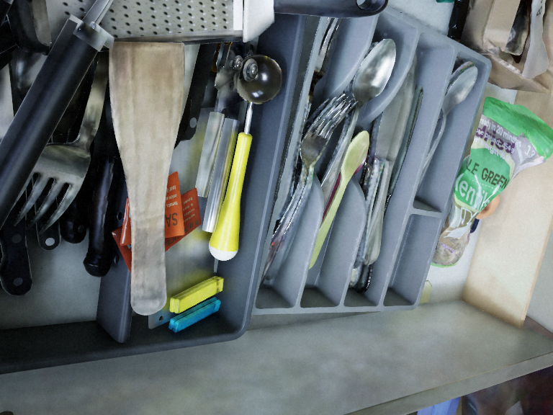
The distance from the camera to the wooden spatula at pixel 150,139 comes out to 0.368 metres.
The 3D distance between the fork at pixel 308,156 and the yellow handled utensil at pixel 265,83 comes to 0.087 metres.
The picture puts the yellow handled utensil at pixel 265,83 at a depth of 0.455 metres.
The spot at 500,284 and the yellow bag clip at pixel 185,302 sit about 0.479 metres from each other.
